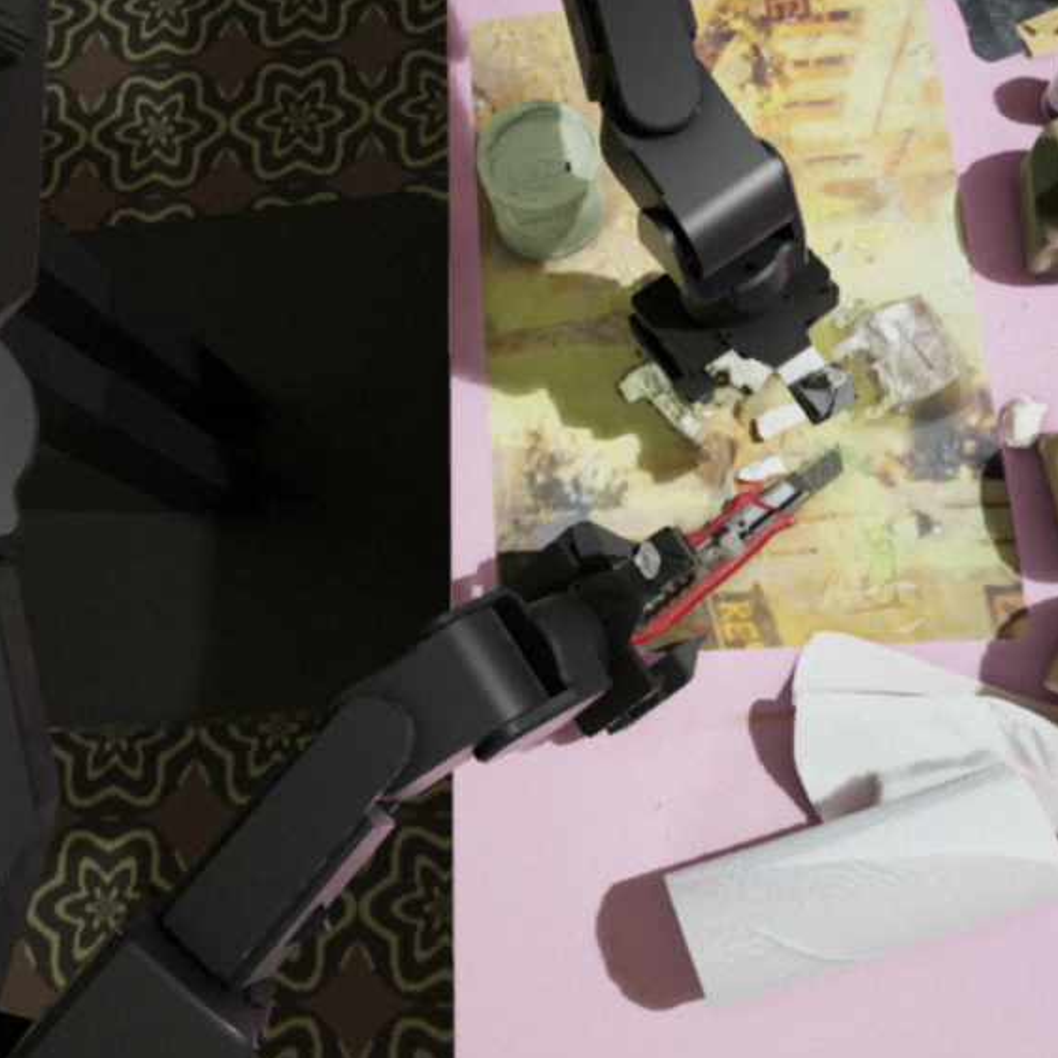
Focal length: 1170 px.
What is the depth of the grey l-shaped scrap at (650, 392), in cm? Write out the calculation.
Actual size: about 5.3 cm
Edge pixels: (633, 371), (681, 431)
Apparent size = sqrt((681 - 633)^2 + (431 - 371)^2) = 77 px
Distance from the camera = focal length * actual size / apparent size = 1170 * 5.3 / 77 = 80.5 cm
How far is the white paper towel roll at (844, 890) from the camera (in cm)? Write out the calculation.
Actual size: about 20.6 cm
Edge pixels: (686, 944), (1050, 822)
Apparent size = sqrt((1050 - 686)^2 + (944 - 822)^2) = 384 px
Distance from the camera = focal length * actual size / apparent size = 1170 * 20.6 / 384 = 62.8 cm
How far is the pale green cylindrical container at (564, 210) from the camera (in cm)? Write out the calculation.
Actual size: about 10.9 cm
Edge pixels: (518, 102), (571, 254)
Apparent size = sqrt((571 - 518)^2 + (254 - 102)^2) = 161 px
Distance from the camera = focal length * actual size / apparent size = 1170 * 10.9 / 161 = 79.2 cm
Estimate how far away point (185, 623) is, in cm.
131.9
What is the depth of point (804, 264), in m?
0.659
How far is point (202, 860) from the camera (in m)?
0.574
